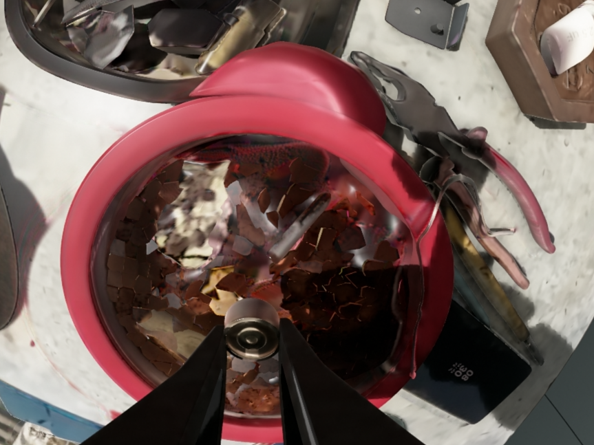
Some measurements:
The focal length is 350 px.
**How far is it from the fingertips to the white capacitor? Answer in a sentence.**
The white capacitor sits 0.214 meters from the gripper's fingertips.

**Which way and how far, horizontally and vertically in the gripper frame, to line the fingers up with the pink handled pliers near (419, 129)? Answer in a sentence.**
The alignment correction needed for the pink handled pliers near (419, 129) in the gripper's own frame is 0.091 meters to the right and 0.054 meters up.

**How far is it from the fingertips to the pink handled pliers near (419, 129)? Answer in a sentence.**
The pink handled pliers near (419, 129) sit 0.141 meters from the gripper's fingertips.

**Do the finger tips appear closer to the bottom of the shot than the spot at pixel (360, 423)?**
No.

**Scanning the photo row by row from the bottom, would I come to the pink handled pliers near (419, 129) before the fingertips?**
No.

